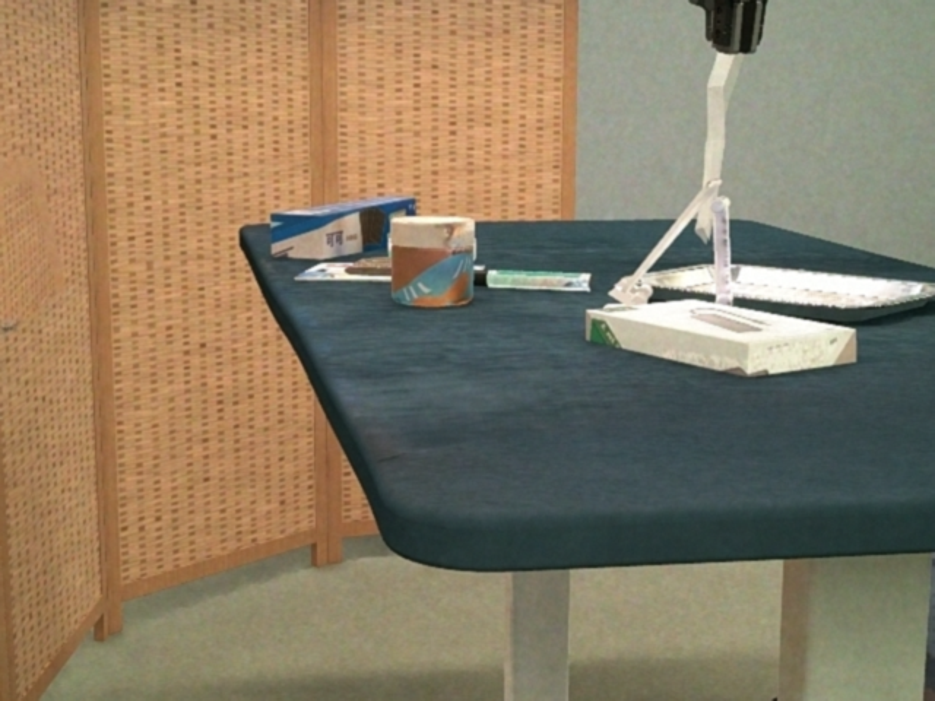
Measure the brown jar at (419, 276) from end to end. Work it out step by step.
Physical size ≈ 7.1 cm
Edges: (391, 276), (472, 276)
Size in the image = 472 − 391 = 81 px
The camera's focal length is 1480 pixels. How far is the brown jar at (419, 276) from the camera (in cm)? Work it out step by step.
Depth = focal length × physical size / size in the image = 1480 × 7.1 / 81 = 129.7 cm
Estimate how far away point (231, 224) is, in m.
2.559
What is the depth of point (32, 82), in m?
2.046
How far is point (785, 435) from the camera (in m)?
0.809
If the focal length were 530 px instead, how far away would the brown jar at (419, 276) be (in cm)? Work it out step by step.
Depth = focal length × physical size / size in the image = 530 × 7.1 / 81 = 46.5 cm
